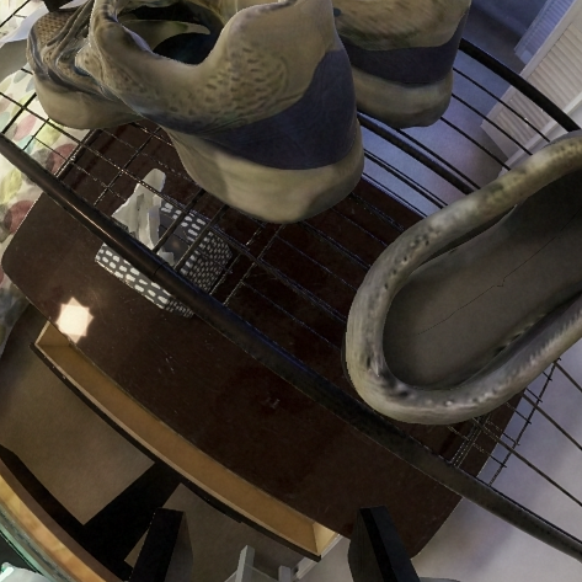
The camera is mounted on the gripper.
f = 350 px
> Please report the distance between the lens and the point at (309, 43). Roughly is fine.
Close to 9 cm.
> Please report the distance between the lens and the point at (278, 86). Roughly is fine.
Close to 10 cm.
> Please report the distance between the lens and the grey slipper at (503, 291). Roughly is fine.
Close to 16 cm.
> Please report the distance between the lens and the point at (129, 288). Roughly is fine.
Close to 48 cm.
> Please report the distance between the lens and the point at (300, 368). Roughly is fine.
Close to 16 cm.
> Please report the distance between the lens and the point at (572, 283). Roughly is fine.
Close to 17 cm.
